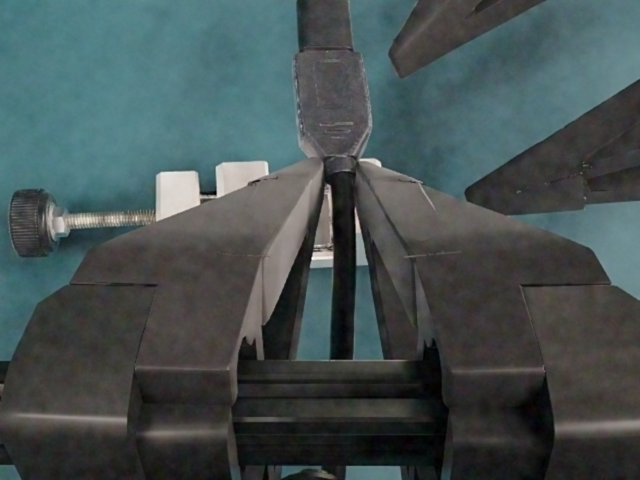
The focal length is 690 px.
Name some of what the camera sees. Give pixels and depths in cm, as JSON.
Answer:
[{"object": "white block clamp", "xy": [44, 229], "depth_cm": 18.3}, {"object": "dark grey connector", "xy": [342, 101], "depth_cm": 16.6}]

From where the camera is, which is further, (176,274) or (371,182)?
(371,182)

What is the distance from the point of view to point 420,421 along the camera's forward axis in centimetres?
8.3

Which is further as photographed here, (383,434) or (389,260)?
(389,260)

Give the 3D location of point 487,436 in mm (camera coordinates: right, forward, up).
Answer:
(19, 79, -22)

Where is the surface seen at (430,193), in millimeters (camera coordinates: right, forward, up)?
(21, 130, 9)

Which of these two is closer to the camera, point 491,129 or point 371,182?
point 371,182

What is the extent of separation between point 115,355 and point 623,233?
192 mm

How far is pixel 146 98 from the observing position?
0.23 m

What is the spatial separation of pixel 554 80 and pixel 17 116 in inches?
7.47

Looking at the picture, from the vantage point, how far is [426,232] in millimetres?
104

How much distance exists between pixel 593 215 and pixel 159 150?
0.473 ft

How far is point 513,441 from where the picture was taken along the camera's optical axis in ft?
0.26

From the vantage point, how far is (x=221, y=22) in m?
0.26

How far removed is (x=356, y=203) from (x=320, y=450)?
8.6 centimetres

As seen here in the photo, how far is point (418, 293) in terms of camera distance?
0.09 meters

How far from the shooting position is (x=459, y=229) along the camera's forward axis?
105mm

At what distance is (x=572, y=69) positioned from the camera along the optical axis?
0.26 meters
